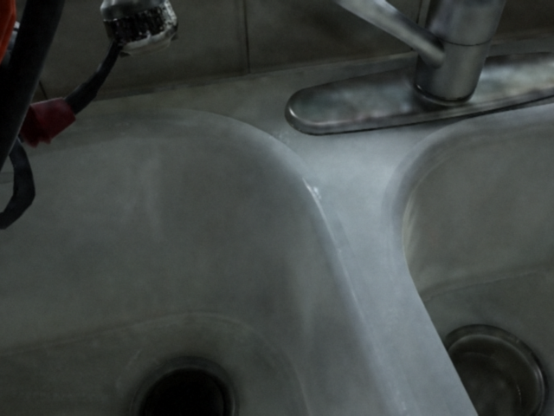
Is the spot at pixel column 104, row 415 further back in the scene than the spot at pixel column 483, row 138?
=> yes
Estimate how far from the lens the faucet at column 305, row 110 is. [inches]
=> 16.3 inches
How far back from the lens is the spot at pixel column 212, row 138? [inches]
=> 16.6 inches
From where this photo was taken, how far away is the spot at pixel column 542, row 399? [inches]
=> 19.3 inches
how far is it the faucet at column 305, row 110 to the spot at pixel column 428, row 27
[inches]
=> 4.1 inches
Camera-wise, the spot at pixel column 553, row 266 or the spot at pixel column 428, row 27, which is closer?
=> the spot at pixel column 428, row 27
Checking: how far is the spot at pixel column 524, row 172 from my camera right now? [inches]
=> 18.5 inches
